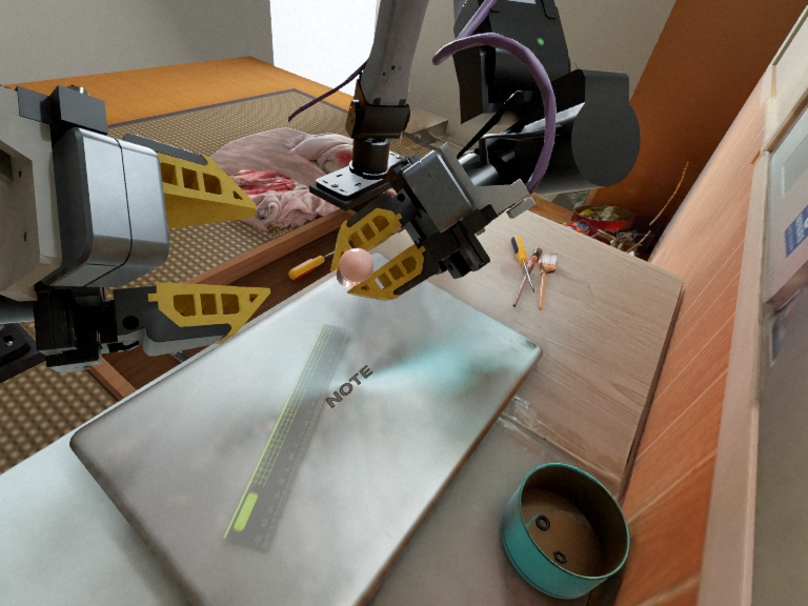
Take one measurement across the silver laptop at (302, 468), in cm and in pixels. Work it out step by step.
Physical span ≈ 36.6 cm
Opposite edges: (154, 557), (524, 335)
Span in pixels = √((524 - 154)² + (557 - 335)²) = 431 px
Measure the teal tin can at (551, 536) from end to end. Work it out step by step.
Physical span ≈ 8.9 cm
Opposite edges: (512, 563), (612, 495)
Span in pixels = √((612 - 512)² + (563 - 495)²) = 121 px
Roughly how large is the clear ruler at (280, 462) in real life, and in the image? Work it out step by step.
Physical span ≈ 20.4 cm
Opposite edges: (244, 543), (342, 328)
Span in pixels = √((342 - 244)² + (543 - 328)²) = 236 px
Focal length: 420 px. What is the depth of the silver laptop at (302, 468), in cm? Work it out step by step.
Distance = focal length × physical span / span in pixels = 420 × 36.6 / 431 = 35.7 cm
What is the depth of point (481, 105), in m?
0.32
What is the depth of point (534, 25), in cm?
31.8
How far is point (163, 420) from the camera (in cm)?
33.3
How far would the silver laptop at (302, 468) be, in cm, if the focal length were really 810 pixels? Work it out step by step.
Distance = focal length × physical span / span in pixels = 810 × 36.6 / 431 = 68.8 cm
